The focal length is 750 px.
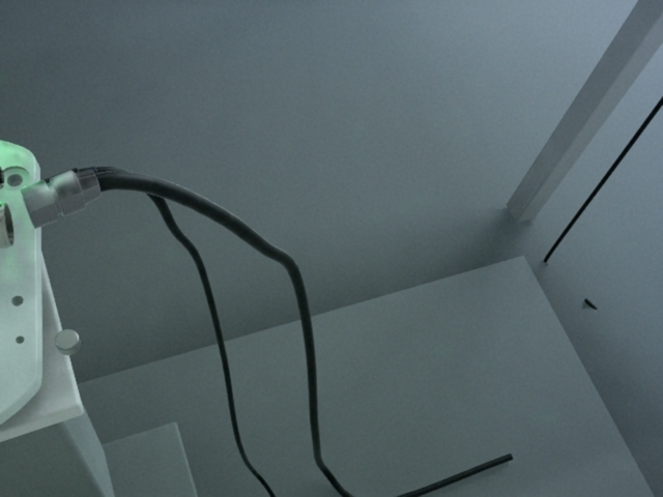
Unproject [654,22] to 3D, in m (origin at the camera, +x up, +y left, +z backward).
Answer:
(0.270, -0.384, -0.891)

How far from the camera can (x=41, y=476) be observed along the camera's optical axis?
634 mm

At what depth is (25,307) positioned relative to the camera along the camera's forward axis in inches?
15.37

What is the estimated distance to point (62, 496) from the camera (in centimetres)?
71.1

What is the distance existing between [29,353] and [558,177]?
0.968 m

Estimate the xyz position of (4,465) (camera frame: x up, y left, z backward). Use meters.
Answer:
(-0.167, 0.251, -0.575)

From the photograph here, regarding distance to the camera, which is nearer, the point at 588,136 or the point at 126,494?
the point at 126,494

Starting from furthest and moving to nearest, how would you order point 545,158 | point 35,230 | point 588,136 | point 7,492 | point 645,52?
point 545,158
point 588,136
point 645,52
point 7,492
point 35,230

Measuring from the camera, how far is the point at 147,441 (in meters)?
1.007

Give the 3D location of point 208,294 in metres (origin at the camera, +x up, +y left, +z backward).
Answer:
(-0.037, 0.099, -0.603)

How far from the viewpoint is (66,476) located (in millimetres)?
660

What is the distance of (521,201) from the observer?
1.254 metres

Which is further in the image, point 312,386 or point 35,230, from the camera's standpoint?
point 312,386

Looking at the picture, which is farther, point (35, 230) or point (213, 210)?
point (213, 210)

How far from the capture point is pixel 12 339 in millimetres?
381

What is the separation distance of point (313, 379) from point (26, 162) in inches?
15.82

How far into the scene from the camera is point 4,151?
43.4 cm

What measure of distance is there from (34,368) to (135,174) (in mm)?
111

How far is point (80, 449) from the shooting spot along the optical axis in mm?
632

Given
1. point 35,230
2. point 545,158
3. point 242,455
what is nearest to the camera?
point 35,230

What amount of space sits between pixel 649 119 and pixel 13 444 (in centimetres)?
81.4

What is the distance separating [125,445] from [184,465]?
83 mm

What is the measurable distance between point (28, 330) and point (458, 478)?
31.06 inches
